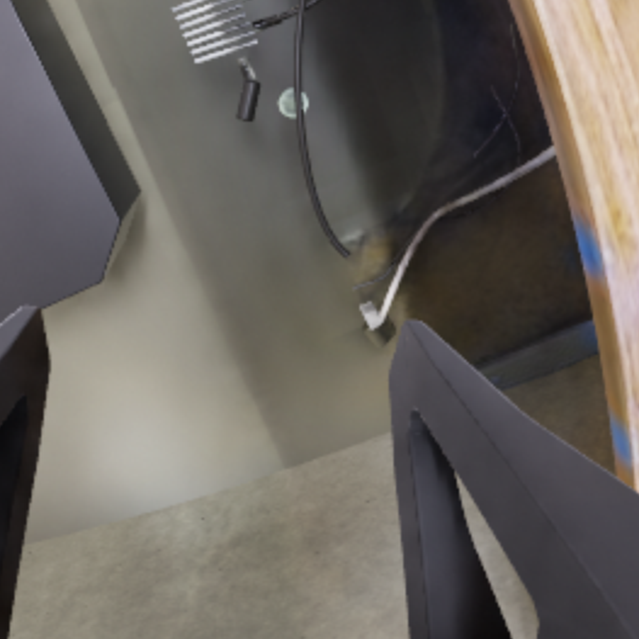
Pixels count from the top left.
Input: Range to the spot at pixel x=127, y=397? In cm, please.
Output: 121.0 cm.
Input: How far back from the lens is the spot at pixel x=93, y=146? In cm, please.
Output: 84.9 cm.
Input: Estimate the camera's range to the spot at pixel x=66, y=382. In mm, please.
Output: 1186 mm.
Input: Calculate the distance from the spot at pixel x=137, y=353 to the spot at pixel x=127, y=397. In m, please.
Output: 0.090 m.
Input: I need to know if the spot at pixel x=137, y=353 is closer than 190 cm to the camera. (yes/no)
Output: Yes.
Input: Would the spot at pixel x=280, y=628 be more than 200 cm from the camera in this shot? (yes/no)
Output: No.
